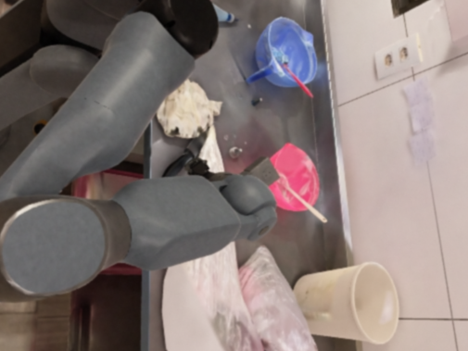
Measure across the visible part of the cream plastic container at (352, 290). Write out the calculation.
Actual size: about 16.4 cm
Edge pixels: (339, 268), (354, 339)
Size in pixels = sqrt((354 - 339)^2 + (339 - 268)^2) = 73 px
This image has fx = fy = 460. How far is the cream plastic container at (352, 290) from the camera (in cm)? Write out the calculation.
Depth = focal length * actual size / size in pixels = 460 * 16.4 / 73 = 103.3 cm
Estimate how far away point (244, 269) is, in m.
1.08
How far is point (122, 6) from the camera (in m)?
0.70
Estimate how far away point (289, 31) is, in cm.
133.4
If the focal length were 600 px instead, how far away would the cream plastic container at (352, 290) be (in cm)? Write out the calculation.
Depth = focal length * actual size / size in pixels = 600 * 16.4 / 73 = 134.8 cm
